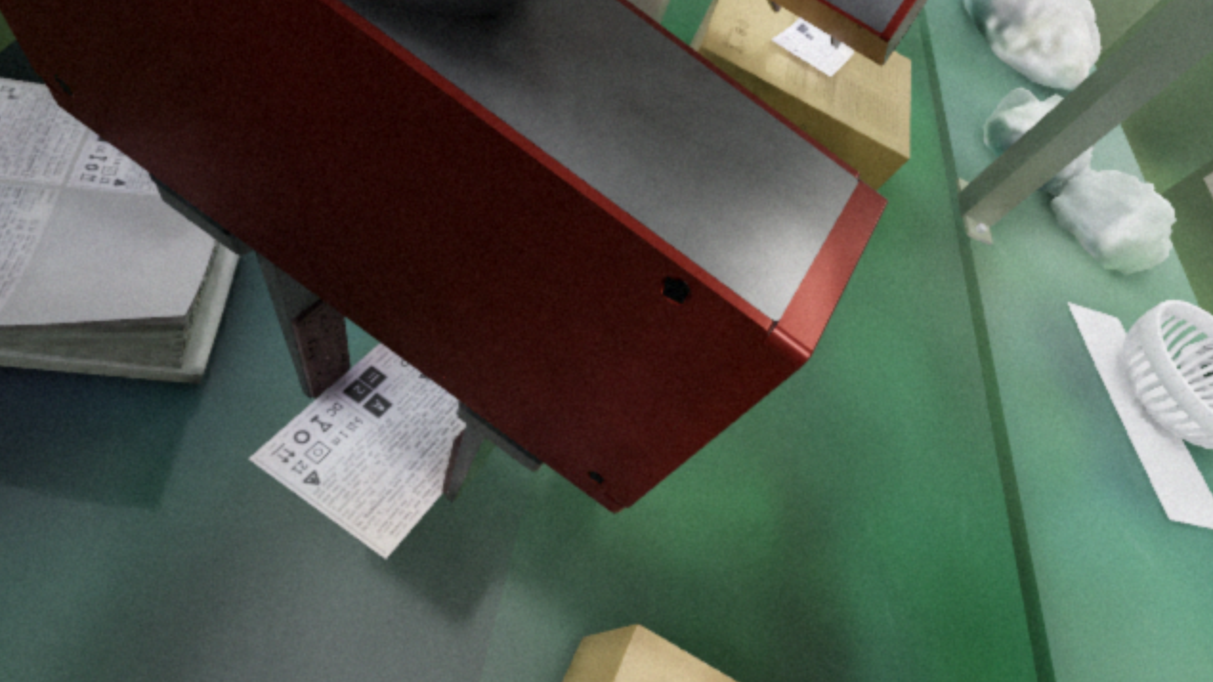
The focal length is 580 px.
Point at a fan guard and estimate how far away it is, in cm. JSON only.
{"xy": [1177, 394], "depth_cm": 56.6}
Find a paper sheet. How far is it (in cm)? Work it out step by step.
Position in the image: (1162, 472)
Opposite edges: (1084, 307), (1202, 527)
Apparent size = √((1202 - 1084)² + (527 - 307)²) = 250 px
True size ≈ 25.4 cm
Depth = focal length · true size / apparent size = 580 · 25.4 / 250 = 58.9 cm
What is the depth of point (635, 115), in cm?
8.3
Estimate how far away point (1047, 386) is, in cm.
58.6
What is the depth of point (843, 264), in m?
0.084
